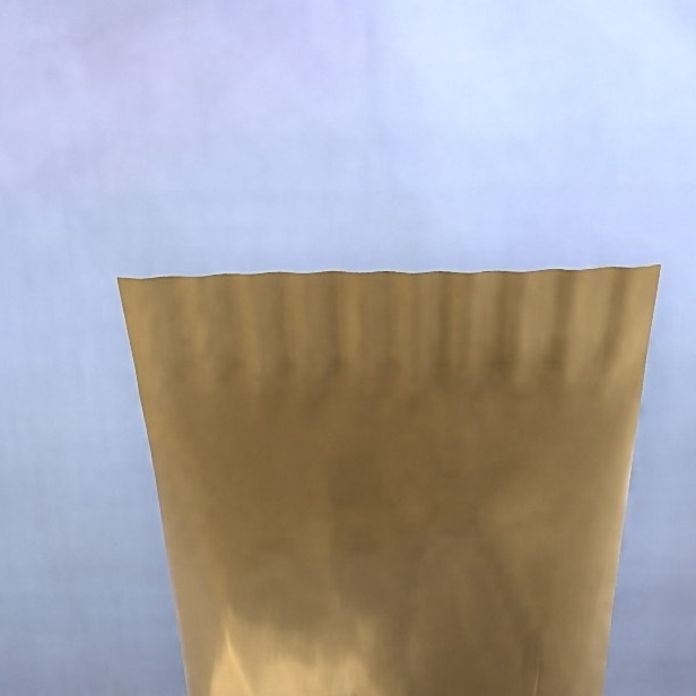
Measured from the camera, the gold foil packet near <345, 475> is 6.7 centimetres away.
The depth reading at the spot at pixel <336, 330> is 6.7 centimetres.
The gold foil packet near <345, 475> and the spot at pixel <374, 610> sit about 0.9 centimetres from each other.
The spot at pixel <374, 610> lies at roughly 6.7 centimetres from the camera.
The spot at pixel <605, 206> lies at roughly 12.8 centimetres from the camera.
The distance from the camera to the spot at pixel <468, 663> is 6.8 centimetres.
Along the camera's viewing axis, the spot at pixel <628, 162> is 12.6 centimetres out.
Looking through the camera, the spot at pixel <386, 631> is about 6.7 centimetres away.
